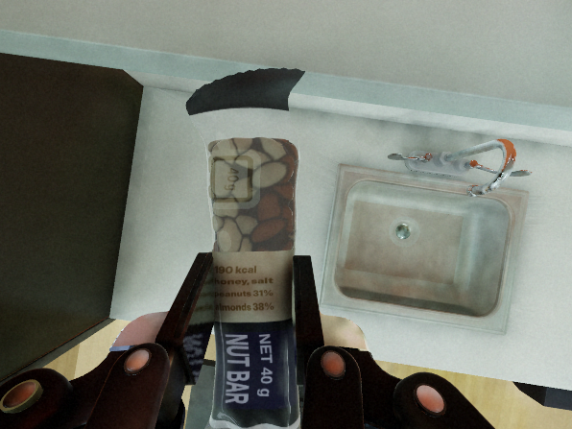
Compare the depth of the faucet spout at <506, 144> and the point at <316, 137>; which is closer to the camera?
faucet spout at <506, 144>
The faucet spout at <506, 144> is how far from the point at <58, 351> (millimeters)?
913
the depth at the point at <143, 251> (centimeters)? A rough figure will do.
66
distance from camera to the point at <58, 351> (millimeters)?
522
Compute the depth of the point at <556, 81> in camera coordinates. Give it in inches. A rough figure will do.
5
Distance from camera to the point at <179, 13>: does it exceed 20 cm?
No.
